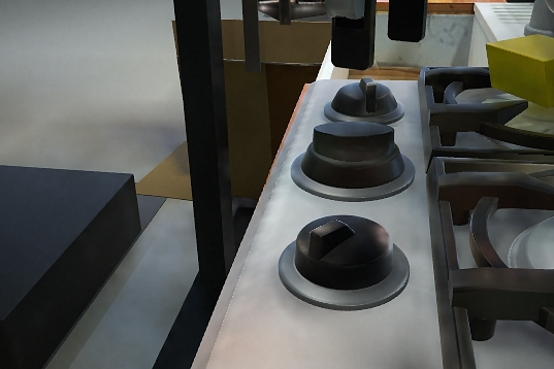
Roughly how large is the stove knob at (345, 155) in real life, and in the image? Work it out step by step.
True size ≈ 4.5 cm
Edge pixels: (304, 155), (401, 155)
Size in the image = 401 - 304 = 97 px
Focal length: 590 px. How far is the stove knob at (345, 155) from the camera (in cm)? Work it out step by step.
Depth = focal length · true size / size in the image = 590 · 4.5 / 97 = 27.4 cm
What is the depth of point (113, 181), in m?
1.242
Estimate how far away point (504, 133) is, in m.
0.287
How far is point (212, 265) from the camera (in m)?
1.064
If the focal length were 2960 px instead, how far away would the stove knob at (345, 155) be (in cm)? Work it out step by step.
Depth = focal length · true size / size in the image = 2960 · 4.5 / 97 = 137.3 cm
